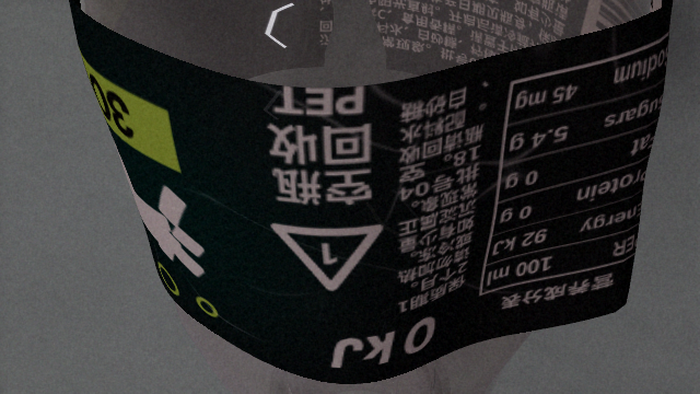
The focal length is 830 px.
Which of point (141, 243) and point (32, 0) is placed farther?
point (141, 243)

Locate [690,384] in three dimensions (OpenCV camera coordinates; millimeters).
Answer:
(78, 43, 192)

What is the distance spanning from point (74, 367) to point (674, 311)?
135 mm

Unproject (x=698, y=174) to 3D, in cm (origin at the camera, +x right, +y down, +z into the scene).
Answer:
(6.3, -0.4, 15.1)

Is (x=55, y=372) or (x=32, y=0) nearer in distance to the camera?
(x=32, y=0)

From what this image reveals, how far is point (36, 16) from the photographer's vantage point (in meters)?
0.134

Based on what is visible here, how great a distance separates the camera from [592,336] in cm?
18.2

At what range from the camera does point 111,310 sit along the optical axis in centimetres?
18.2

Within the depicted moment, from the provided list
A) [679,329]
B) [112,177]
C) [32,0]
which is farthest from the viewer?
[679,329]

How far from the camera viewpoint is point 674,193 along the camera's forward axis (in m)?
0.154

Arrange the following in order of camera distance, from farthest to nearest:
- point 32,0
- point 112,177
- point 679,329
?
point 679,329 → point 112,177 → point 32,0

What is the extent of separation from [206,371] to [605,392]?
3.68 inches

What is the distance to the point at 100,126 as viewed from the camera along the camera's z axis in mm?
148

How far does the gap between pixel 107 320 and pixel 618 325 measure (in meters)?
0.111

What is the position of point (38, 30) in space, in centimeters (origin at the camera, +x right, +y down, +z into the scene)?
(-5.1, -2.7, 13.6)

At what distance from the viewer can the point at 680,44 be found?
0.133m

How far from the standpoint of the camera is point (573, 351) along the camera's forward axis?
18.6 centimetres

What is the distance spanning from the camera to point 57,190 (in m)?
0.159

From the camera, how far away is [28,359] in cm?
19.5

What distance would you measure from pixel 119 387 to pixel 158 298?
0.118ft

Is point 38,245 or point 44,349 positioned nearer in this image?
point 38,245

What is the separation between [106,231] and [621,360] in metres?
0.115

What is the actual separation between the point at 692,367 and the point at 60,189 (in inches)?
5.55
